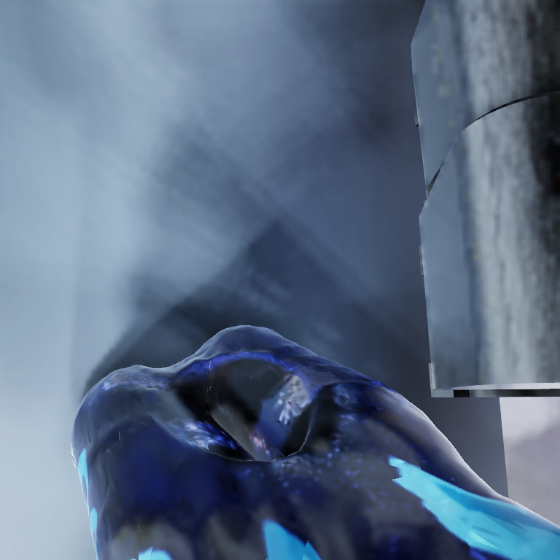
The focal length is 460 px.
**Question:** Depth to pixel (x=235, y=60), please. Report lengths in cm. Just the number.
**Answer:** 21.4

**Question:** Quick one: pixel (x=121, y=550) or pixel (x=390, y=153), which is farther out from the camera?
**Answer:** pixel (x=390, y=153)

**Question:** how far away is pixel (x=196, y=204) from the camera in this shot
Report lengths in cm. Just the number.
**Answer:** 21.6

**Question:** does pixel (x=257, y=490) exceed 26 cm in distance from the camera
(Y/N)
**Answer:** N.

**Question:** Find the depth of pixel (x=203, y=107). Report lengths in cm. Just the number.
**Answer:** 21.0

